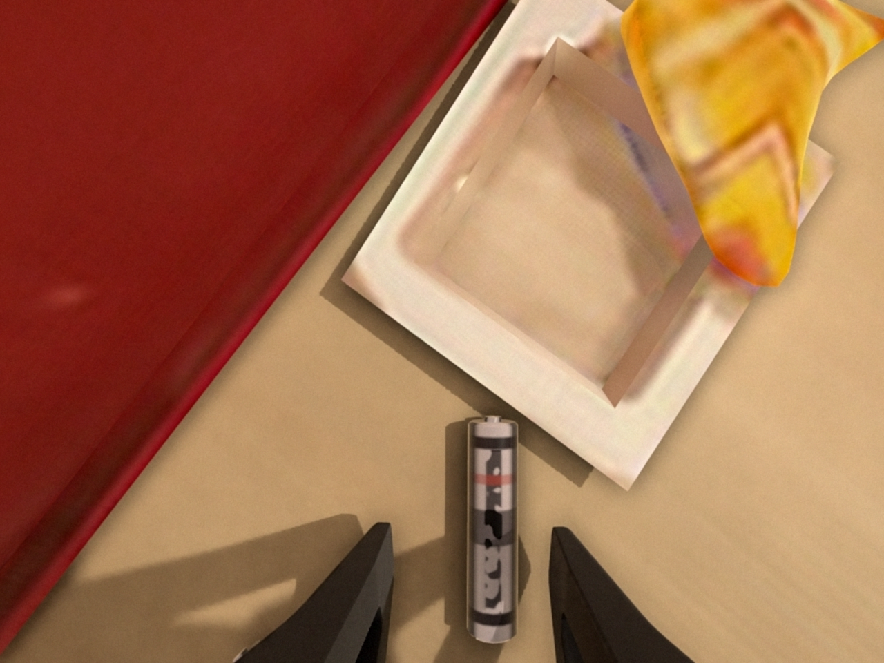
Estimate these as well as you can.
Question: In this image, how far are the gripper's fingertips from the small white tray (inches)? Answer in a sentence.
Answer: The small white tray is 3.2 inches away.

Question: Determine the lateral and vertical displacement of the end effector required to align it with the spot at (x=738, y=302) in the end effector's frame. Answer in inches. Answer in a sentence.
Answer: To center the spot at (x=738, y=302) on the tool axis, the gripper moves 2.0 inches right and 1.8 inches up.

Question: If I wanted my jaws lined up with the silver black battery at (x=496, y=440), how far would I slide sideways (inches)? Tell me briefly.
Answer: Roughly 0.2 inches right for the silver black battery at (x=496, y=440).

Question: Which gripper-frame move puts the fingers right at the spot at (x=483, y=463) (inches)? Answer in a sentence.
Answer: Move the gripper 0.1 inches right, 0.6 inches up and 0.3 inches forward.

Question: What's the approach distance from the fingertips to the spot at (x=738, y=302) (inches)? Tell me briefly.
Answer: 0.8 inches ahead.

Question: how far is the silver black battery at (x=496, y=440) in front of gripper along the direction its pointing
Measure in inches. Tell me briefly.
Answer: Estimated 0.4 inches.

